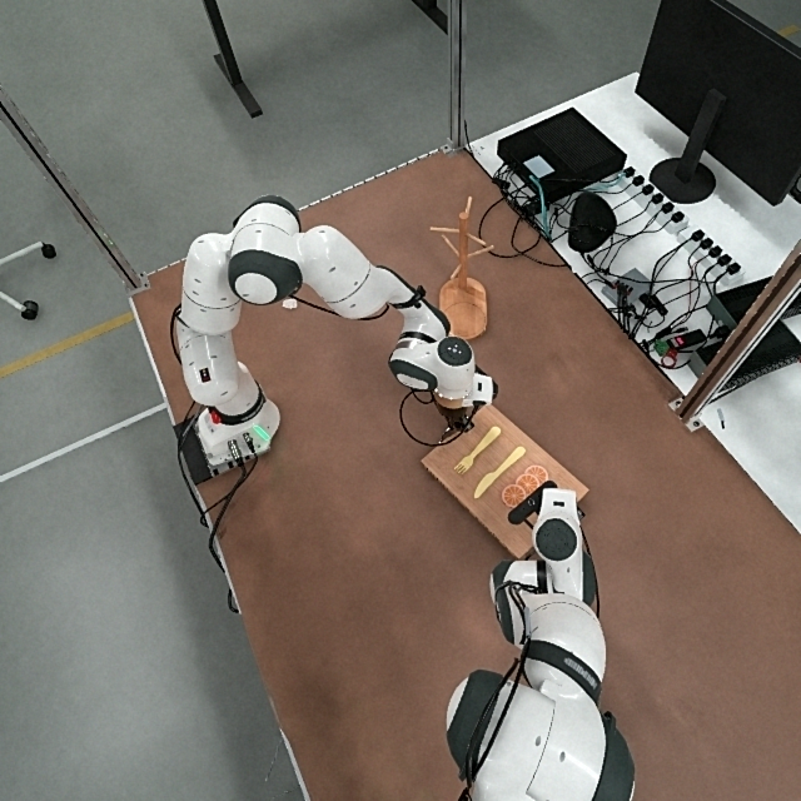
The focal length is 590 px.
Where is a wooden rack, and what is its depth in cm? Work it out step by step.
Location: (453, 298)
Endpoints: (459, 218), (474, 339)
Span in pixels = √((474 − 459)² + (339 − 218)²) = 122 px
Real span ≈ 32.8 cm
Distance from the camera = focal length × real span / span in pixels = 590 × 32.8 / 122 = 158.6 cm
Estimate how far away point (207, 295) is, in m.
1.065
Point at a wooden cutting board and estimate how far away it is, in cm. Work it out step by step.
Location: (491, 506)
Endpoints: (469, 511), (536, 444)
Span in pixels = √((536 − 469)² + (511 − 444)²) = 95 px
Real span ≈ 23.7 cm
Distance from the camera = focal length × real span / span in pixels = 590 × 23.7 / 95 = 147.2 cm
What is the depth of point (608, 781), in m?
0.635
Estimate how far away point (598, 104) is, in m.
2.075
